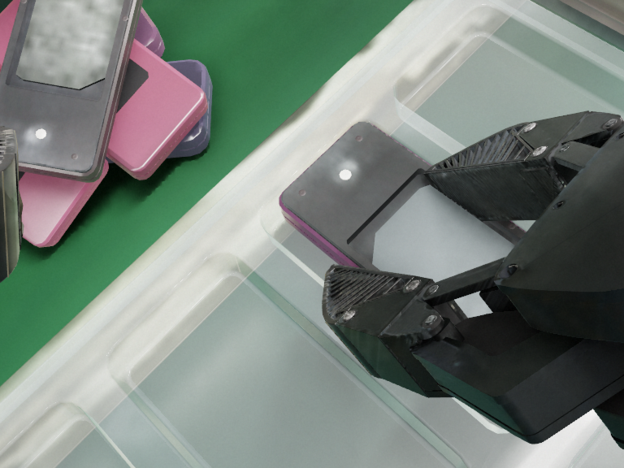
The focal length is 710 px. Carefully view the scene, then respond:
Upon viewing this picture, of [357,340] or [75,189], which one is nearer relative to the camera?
[357,340]

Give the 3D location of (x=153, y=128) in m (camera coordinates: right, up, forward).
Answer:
(-0.076, 0.051, 0.340)

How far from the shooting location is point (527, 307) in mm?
148

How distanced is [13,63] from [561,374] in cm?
28.5

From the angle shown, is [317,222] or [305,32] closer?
[317,222]

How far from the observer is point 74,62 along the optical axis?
13.05 inches

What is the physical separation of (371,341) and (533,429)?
0.202ft

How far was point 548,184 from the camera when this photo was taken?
0.740 ft

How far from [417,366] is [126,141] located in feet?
0.658

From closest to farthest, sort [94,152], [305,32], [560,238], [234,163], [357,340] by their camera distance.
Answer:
[560,238], [357,340], [94,152], [234,163], [305,32]

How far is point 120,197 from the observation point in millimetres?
366

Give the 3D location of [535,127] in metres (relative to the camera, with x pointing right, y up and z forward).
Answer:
(0.077, 0.036, 0.245)

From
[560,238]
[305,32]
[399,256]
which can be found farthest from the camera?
[305,32]

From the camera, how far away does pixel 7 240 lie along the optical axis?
16.0cm

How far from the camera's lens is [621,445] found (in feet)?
0.533

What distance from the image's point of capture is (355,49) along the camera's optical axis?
391 millimetres

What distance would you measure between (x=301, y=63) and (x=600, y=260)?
282 mm

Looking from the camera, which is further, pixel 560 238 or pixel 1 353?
pixel 1 353

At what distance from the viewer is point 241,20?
1.344 ft

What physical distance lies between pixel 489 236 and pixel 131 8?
0.200 meters

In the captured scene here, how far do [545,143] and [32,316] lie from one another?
24.8 centimetres

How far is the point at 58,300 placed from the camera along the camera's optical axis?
0.344m

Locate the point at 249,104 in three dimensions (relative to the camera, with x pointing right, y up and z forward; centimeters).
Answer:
(-3.4, 7.0, 38.3)
